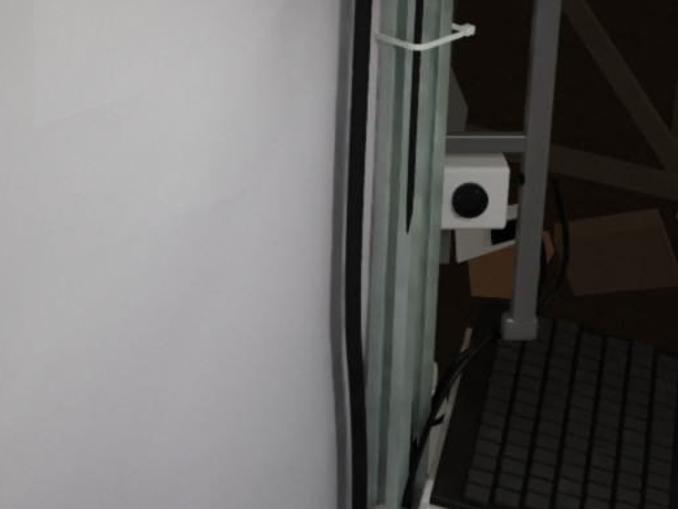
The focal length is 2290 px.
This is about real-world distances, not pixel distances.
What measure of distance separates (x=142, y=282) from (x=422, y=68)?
0.211 meters

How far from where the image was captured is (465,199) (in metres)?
1.376

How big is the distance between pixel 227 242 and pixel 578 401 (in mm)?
377

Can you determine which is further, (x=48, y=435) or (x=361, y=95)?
(x=361, y=95)

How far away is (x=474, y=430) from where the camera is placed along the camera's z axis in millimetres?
1505

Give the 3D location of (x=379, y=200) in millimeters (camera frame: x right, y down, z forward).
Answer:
(24, -32, 1363)

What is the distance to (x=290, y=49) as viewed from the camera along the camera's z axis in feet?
4.165

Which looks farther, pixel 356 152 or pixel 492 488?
pixel 492 488

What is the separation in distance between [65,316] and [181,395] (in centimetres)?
11.7

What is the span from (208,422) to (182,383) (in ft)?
0.130

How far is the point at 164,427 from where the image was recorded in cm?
128.8

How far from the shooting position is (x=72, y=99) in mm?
1153

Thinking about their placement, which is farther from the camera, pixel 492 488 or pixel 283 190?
pixel 492 488

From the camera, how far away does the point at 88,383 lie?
4.031 ft

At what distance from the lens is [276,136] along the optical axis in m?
1.284

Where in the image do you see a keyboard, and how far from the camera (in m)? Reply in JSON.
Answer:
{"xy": [534, 420], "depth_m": 1.535}

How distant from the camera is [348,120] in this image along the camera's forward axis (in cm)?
132.9

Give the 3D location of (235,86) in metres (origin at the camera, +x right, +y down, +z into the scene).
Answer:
(-0.056, -0.091, 1.244)
